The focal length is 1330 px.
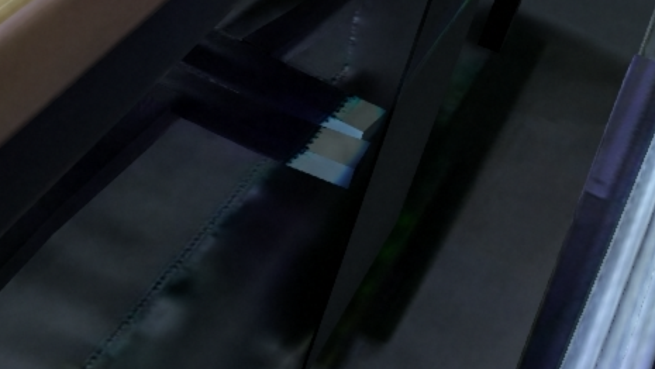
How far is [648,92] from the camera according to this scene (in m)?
0.624

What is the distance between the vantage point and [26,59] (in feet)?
1.088

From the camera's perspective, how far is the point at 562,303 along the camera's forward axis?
0.485 metres

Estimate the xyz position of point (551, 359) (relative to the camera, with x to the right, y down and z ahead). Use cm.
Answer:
(7.5, 5.9, 45.9)

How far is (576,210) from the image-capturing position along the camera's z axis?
536mm

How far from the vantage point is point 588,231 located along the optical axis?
52.4 centimetres

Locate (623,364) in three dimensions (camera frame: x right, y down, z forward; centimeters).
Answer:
(9.1, 5.6, 42.2)

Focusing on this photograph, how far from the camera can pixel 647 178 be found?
51.0 cm

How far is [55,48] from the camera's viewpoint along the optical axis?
13.67 inches

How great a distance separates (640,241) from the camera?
1.565 feet

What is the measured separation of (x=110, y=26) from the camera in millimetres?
379

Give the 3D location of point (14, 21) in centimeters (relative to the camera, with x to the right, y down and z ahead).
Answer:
(-7.5, -3.9, 31.8)
